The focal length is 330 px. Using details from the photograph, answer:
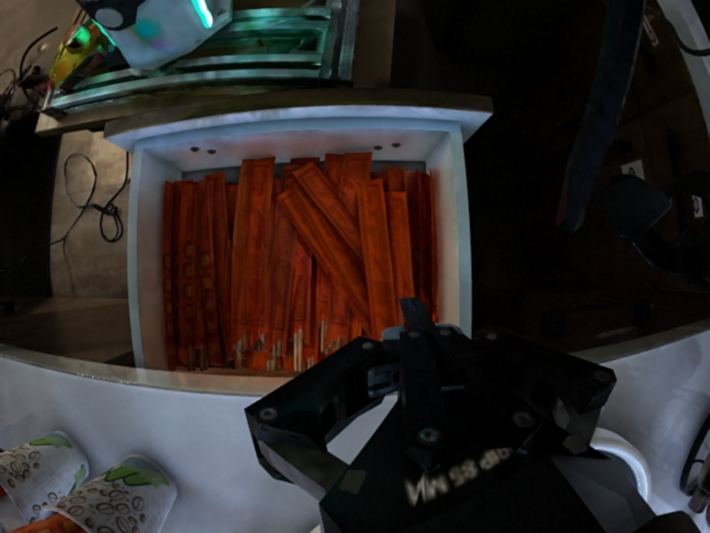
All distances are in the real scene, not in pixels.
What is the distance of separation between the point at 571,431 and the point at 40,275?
181.7cm

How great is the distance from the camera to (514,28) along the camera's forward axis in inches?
31.67

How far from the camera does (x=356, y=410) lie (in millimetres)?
116

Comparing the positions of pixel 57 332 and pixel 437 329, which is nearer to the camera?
pixel 437 329

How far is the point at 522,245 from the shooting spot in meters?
1.113

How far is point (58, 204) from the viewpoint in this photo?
1047 mm

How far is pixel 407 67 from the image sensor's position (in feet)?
3.583

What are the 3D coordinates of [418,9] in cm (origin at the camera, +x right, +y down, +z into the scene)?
(27.2, -110.2, 109.1)

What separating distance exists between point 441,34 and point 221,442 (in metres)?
1.248

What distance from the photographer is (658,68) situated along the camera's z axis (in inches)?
13.83

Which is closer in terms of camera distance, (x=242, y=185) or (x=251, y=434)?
(x=251, y=434)

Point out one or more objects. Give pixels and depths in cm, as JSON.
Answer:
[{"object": "paper cup", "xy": [105, 506], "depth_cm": 13.8}, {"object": "pack", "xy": [205, 254], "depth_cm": 35.1}]

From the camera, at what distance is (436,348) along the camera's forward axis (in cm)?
12.0

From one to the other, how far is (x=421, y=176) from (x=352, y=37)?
0.188 metres

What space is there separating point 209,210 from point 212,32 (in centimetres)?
22.5

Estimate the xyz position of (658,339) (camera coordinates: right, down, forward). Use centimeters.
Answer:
(34.9, 8.3, 25.6)

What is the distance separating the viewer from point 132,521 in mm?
146

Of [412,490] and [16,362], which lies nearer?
[412,490]
